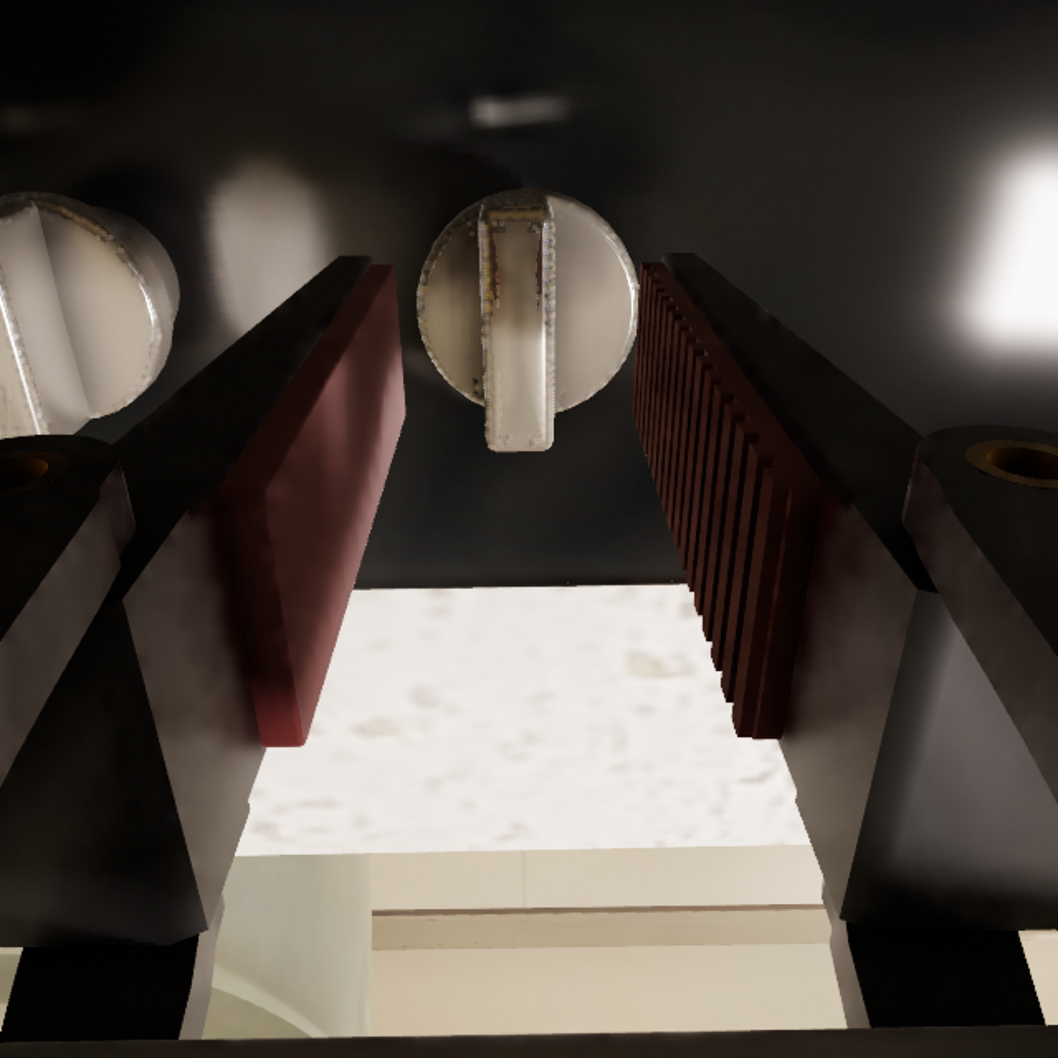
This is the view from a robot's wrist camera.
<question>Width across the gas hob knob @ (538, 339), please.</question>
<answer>~40 mm</answer>
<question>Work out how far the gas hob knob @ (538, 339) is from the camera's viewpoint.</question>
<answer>~146 mm</answer>
